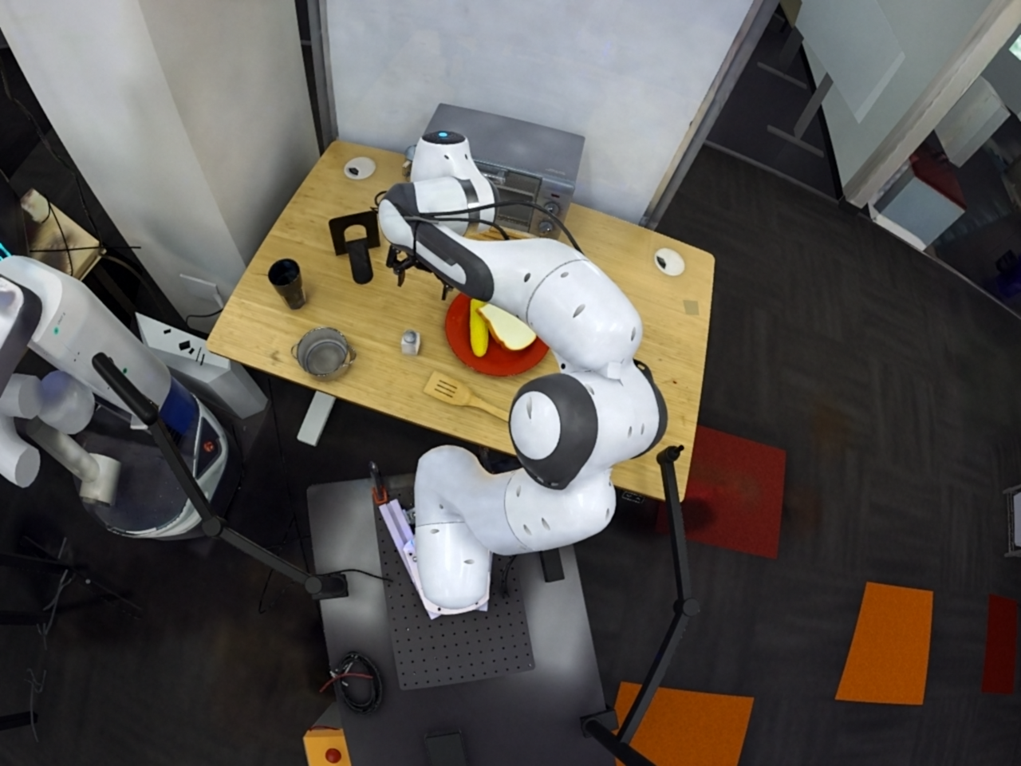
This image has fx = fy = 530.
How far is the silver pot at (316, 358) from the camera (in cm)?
120.0
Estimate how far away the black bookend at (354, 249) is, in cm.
134.8
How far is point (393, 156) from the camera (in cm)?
143.9
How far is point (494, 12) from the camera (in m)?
1.020
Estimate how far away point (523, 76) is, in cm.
117.0
